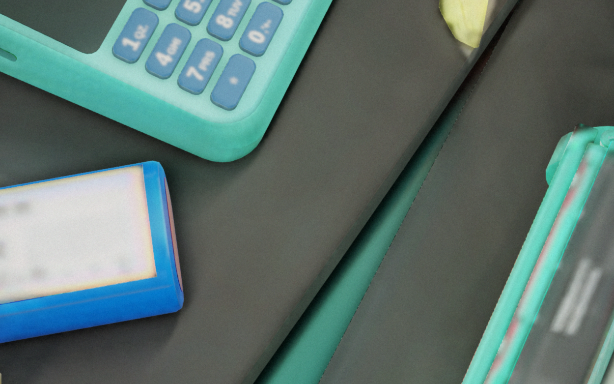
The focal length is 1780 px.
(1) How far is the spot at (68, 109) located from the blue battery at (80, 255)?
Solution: 55 mm
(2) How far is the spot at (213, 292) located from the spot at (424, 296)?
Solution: 49 mm
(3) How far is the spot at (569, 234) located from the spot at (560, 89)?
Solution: 97 mm
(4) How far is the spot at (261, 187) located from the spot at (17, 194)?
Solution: 58 mm
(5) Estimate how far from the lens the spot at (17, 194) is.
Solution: 404 mm
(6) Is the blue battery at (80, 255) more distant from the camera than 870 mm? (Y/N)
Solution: N
